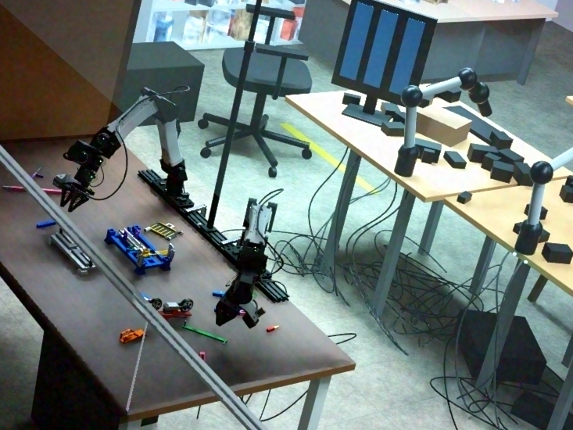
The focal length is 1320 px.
dist the spot at pixel [152, 192] to the motorbike at pixel [166, 312]:
0.85 meters
the motorbike at pixel [166, 312] z-depth:
4.02 meters
the spot at pixel [102, 401] vs the ramp at pixel [163, 228] closest:
The spot at pixel [102, 401]
the ramp at pixel [163, 228] ↔ the spot at pixel [44, 283] distance:
0.59 meters
